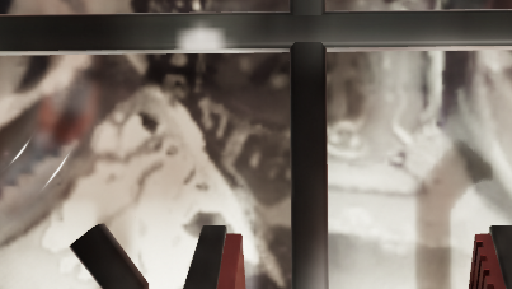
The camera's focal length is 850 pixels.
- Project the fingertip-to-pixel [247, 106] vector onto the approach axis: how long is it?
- About 0.122 metres along the axis.
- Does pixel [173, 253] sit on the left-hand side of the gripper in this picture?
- Yes.
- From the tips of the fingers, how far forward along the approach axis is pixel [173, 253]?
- Roughly 0.094 metres ahead of the tips.
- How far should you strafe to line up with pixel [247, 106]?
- 0.032 metres left.
